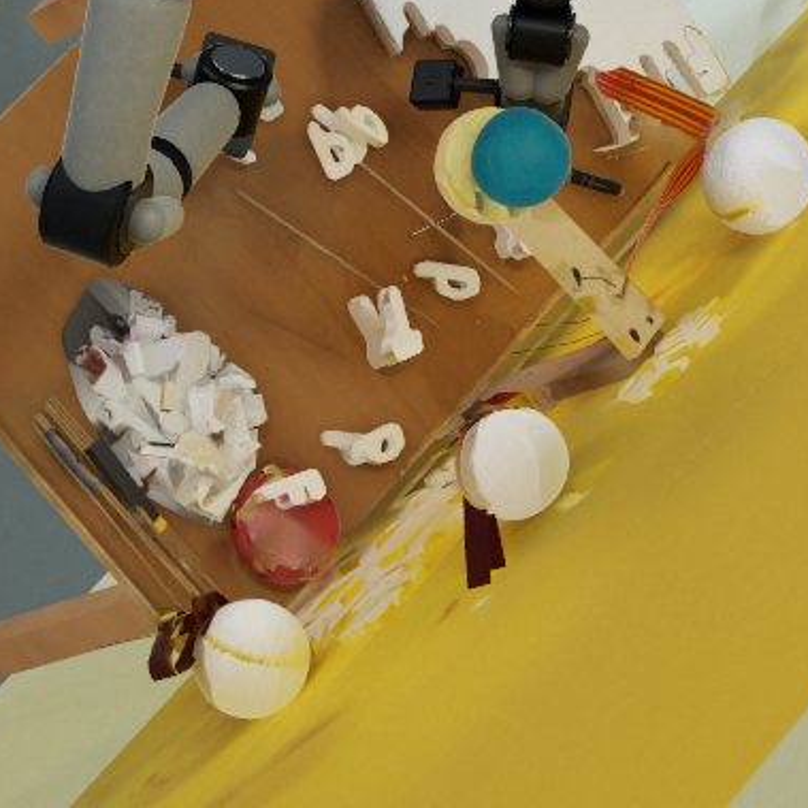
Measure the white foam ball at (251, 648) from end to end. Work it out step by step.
Physical size ≈ 9.9 cm
Opposite edges: (251, 599), (251, 717)
Size in the image = 717 − 599 = 118 px
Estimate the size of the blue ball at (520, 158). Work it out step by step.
Physical size ≈ 8.3 cm
Opposite edges: (499, 203), (543, 114)
Size in the image = √((543 − 499)² + (203 − 114)²) = 99 px
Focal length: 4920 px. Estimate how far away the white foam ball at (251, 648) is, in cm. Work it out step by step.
Depth = focal length × physical size ÷ size in the image = 4920 × 9.9 ÷ 118 = 412.8 cm
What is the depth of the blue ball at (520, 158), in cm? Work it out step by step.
Depth = focal length × physical size ÷ size in the image = 4920 × 8.3 ÷ 99 = 412.5 cm
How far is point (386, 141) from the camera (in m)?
4.479
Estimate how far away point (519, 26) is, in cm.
429.7
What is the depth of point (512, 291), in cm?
452.5
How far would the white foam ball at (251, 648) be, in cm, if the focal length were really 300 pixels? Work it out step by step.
Depth = focal length × physical size ÷ size in the image = 300 × 9.9 ÷ 118 = 25.2 cm
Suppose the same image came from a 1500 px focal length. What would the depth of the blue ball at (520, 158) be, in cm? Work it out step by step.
Depth = focal length × physical size ÷ size in the image = 1500 × 8.3 ÷ 99 = 125.8 cm
